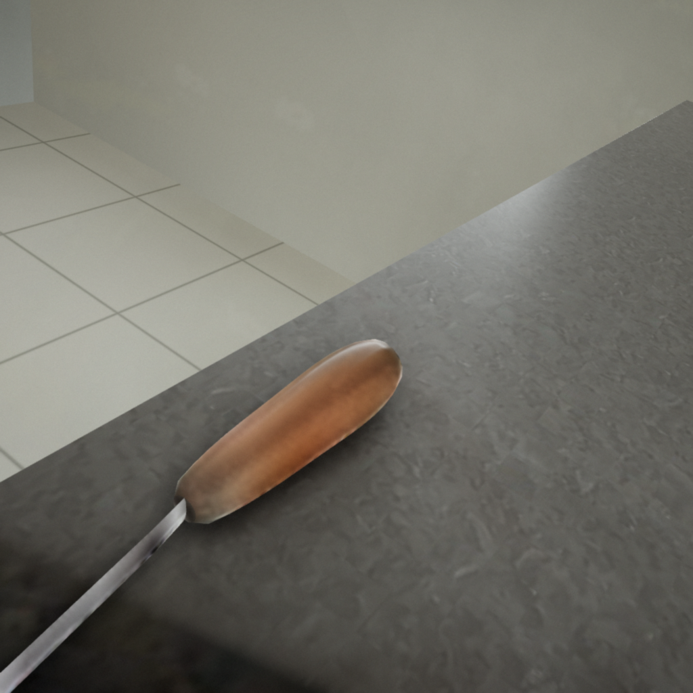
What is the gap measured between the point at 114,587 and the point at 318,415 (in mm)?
90

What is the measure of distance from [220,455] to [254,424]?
1.8 cm

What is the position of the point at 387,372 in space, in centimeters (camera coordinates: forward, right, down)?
(28.7, 1.7, 1.1)

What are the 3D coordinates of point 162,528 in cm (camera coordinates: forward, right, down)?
(21.0, -5.5, 5.4)

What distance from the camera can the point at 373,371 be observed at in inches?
11.04

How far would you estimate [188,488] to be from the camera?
0.223m

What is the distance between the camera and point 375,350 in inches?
11.41

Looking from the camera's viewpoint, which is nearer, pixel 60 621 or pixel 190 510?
pixel 60 621

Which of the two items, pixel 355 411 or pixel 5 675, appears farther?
pixel 355 411

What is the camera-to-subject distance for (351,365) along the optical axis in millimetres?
277

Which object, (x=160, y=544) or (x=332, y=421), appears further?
(x=332, y=421)

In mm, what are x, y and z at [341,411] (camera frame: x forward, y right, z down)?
(263, -2, 24)

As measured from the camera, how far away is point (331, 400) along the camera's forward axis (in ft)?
0.858

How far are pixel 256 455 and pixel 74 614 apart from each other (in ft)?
0.237

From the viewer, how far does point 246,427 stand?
0.242 m

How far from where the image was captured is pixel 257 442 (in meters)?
0.237

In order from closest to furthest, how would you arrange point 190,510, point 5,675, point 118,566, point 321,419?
point 5,675, point 118,566, point 190,510, point 321,419

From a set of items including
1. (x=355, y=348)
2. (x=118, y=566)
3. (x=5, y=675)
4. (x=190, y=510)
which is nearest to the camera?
(x=5, y=675)

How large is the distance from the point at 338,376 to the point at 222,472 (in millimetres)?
63

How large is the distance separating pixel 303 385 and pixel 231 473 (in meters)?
0.049

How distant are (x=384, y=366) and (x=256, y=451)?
73 mm

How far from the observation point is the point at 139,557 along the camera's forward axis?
0.204m

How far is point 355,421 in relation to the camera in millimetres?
271
